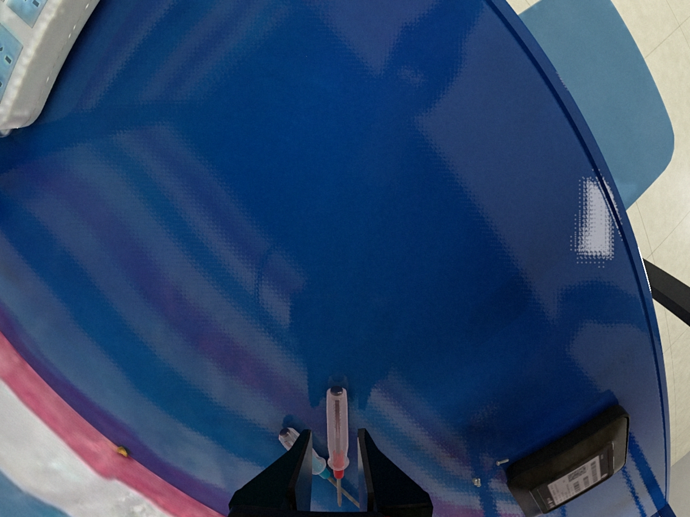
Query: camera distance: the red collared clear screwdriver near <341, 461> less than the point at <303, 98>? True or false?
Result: false
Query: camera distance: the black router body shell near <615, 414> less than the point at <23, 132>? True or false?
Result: false
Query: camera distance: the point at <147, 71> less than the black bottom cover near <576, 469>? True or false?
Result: true
